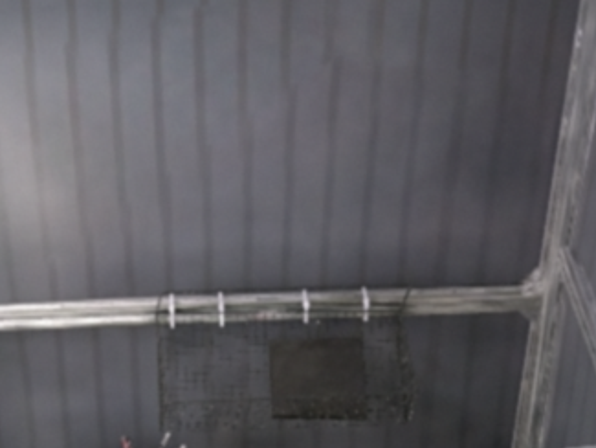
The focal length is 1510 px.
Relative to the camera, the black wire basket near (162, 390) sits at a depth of 2.15 m.
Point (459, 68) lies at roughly 2.04 m from the camera.
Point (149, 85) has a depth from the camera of 2.01 m.
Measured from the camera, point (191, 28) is 1.96 m away.
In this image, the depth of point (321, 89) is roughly 2.04 m.
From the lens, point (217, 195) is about 2.12 m away.
